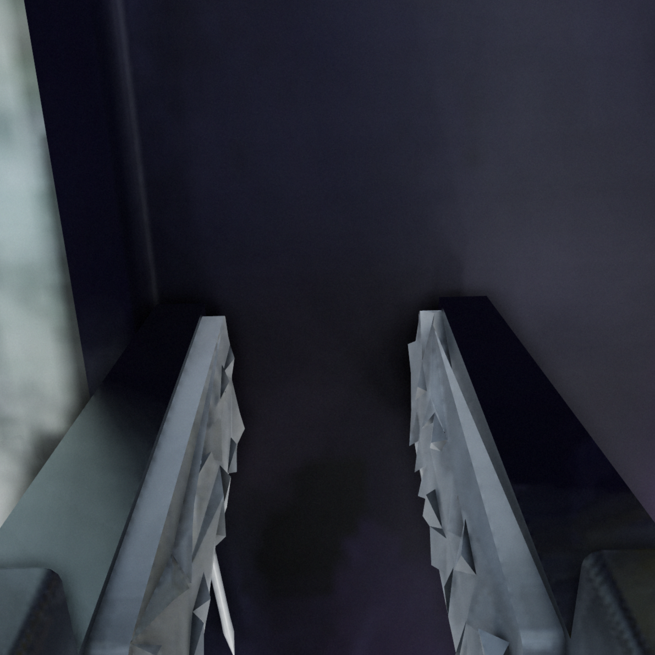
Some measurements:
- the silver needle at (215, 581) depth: 3.2 inches
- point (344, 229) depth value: 2.8 inches
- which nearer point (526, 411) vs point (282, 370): point (526, 411)
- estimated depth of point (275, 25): 2.5 inches
